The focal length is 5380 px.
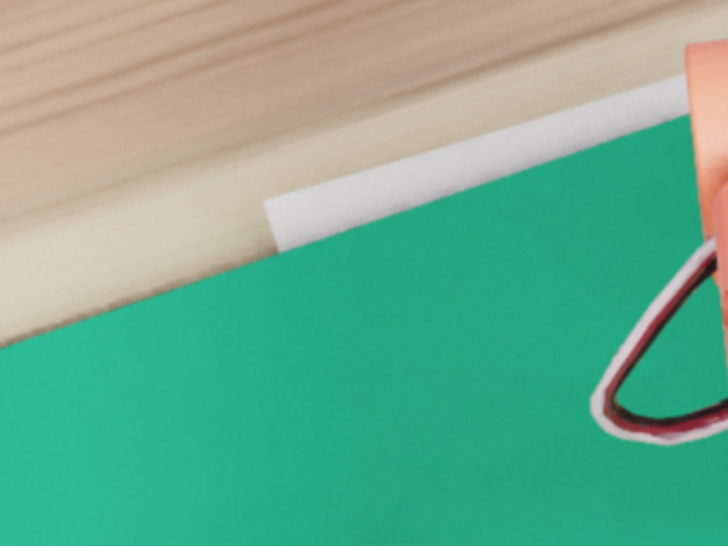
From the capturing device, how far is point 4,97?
2.978ft

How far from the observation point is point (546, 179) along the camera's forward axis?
0.877m

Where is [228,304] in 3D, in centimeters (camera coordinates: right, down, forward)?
(-2.2, 0.5, 87.5)

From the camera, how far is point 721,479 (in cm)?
85.1

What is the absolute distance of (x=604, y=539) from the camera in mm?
850

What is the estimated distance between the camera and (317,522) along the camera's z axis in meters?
0.857

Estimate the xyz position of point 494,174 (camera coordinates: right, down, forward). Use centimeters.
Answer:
(2.2, -1.6, 88.8)

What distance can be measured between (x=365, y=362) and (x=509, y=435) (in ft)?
0.089

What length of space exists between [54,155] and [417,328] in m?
0.075

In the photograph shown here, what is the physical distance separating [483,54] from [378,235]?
4.2cm

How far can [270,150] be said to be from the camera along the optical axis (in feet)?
2.943

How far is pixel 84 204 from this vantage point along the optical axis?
897 mm

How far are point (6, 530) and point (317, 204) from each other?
7.7 cm

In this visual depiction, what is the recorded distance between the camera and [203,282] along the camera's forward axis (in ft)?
2.879

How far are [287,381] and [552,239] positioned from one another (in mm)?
49

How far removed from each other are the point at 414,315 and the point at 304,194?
0.111ft

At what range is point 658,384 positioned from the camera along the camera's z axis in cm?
86.0

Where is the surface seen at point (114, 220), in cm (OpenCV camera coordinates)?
(-4.2, -0.9, 89.5)
